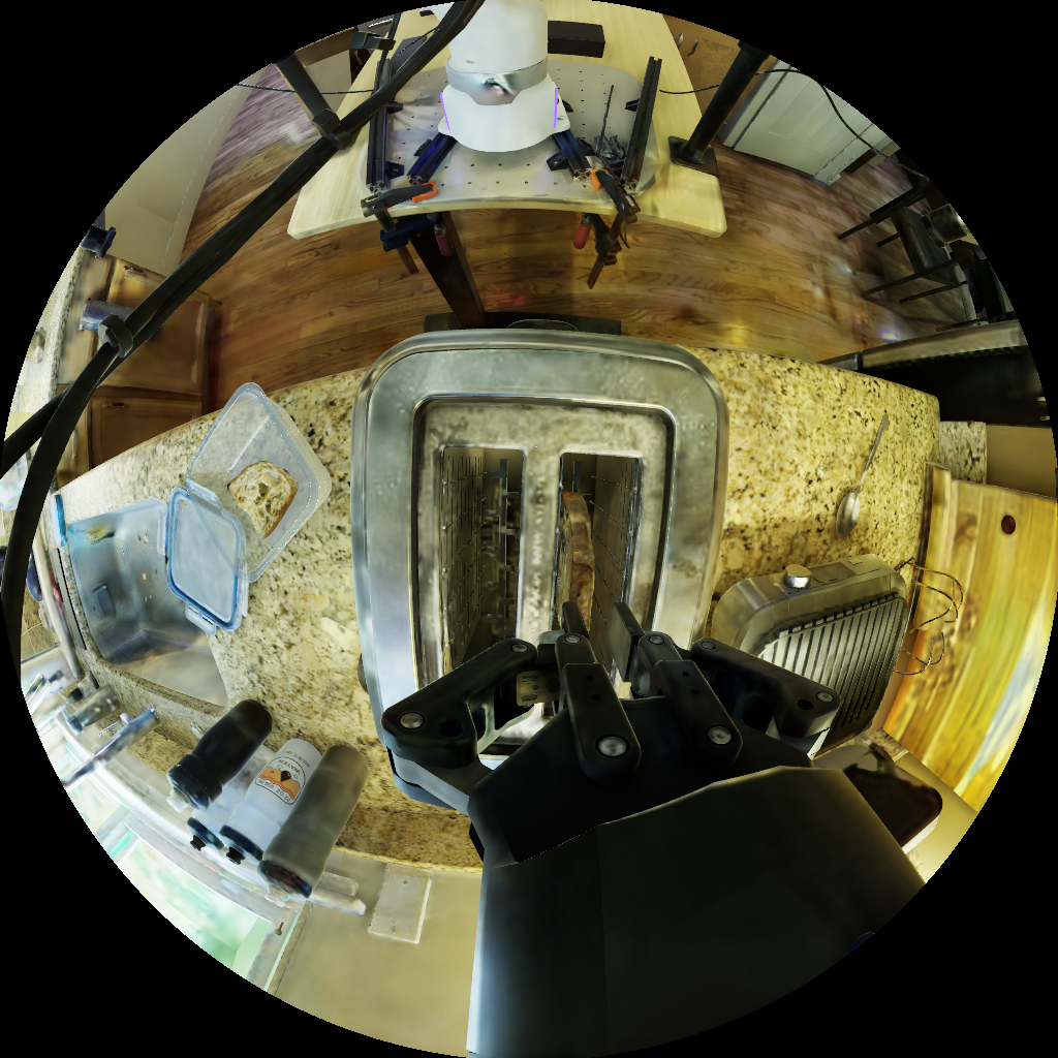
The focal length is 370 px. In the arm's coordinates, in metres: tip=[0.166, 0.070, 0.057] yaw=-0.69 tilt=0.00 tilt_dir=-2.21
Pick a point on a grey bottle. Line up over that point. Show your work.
Grey bottle: at (315, 808)
Where the gripper would land: (586, 603)
Error right in the image: about -0.272 m
Error up in the image: about -0.323 m
Image right, in the arm's axes = (cos(yaw), sin(yaw)) = (cos(-0.69), sin(-0.69)) = (0.771, -0.637)
Image up, in the arm's axes = (-sin(yaw), cos(yaw)) = (0.637, 0.771)
Move = error right * image right + error up * image up = -0.272 * (0.771, -0.637) + (-0.323) * (0.637, 0.771) = (-0.415, -0.076) m
Goal = tip + move = (0.166, 0.070) + (-0.415, -0.076) = (-0.249, -0.006) m
Distance to move = sqrt((-0.415)^2 + (-0.076)^2) = 0.422 m
Lined up before the move (within 0.02 m)? 0.422 >= 0.02, so no
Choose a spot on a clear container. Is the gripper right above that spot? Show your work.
Clear container: at (249, 421)
Where the gripper would land: (586, 603)
Error right in the image: about -0.346 m
Error up in the image: about 0.118 m
Image right, in the arm's axes = (cos(yaw), sin(yaw)) = (cos(-0.69), sin(-0.69)) = (0.771, -0.637)
Image up, in the arm's axes = (-sin(yaw), cos(yaw)) = (0.637, 0.771)
Move = error right * image right + error up * image up = -0.346 * (0.771, -0.637) + 0.118 * (0.637, 0.771) = (-0.192, 0.311) m
Goal = tip + move = (0.166, 0.070) + (-0.192, 0.311) = (-0.026, 0.381) m
Distance to move = sqrt((-0.192)^2 + 0.311^2) = 0.365 m
Lined up (within 0.02 m)? 0.365 >= 0.02, so no
